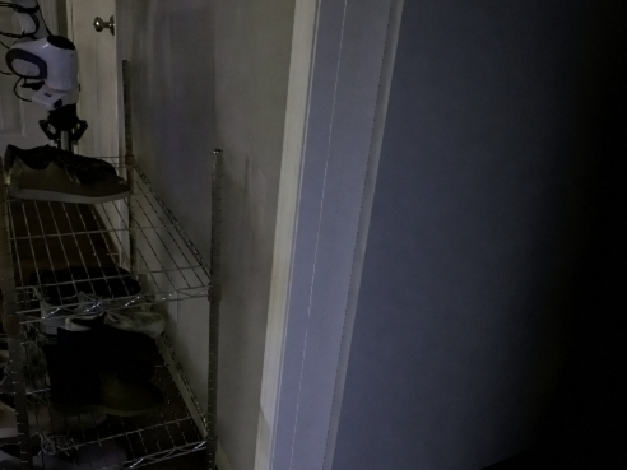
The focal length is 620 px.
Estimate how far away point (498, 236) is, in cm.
136.7
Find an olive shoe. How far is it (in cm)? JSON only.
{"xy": [93, 394], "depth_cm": 152.3}
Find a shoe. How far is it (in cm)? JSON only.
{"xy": [36, 175], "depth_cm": 157.1}
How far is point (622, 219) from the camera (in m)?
2.029
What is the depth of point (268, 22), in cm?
111.3
